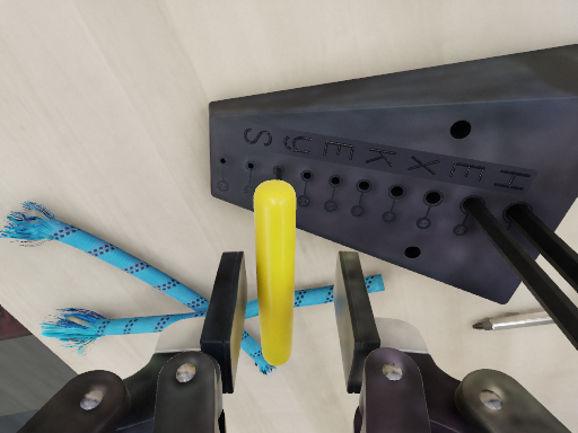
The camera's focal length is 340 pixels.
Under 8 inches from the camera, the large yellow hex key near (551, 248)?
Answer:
Yep.
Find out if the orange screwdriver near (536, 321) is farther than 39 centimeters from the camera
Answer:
Nope.
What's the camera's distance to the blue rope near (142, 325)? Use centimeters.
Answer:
26.4 centimeters.
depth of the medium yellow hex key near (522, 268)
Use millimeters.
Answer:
139 millimeters.
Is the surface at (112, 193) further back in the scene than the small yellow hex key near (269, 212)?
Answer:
Yep.
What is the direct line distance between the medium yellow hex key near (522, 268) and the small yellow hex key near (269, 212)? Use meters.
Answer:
0.112 meters.
